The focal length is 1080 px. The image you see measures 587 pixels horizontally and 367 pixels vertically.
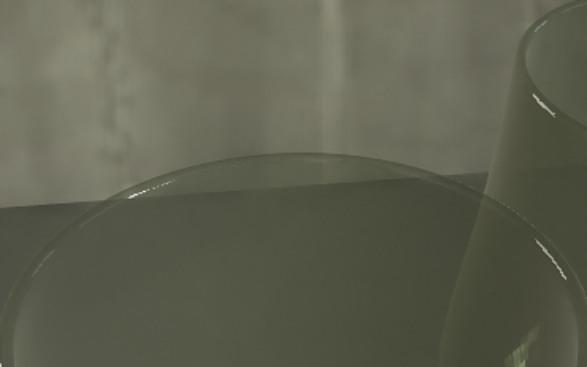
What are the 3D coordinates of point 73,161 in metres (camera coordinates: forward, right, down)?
(0.338, -0.068, -0.007)

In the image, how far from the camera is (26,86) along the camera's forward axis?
0.32 m

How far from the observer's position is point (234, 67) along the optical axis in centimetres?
32.7

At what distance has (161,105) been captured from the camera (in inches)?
13.02

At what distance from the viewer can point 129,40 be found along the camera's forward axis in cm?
31.8

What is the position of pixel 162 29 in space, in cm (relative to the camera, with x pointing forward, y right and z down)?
(31.8, -3.8, -4.5)

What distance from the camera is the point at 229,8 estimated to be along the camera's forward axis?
317 mm

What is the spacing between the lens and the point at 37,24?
1.026ft

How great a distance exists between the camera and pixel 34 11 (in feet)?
1.02

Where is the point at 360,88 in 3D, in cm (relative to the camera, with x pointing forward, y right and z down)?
(33.5, 2.1, -2.9)

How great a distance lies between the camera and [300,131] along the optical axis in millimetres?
341

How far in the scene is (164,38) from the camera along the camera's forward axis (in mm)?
319
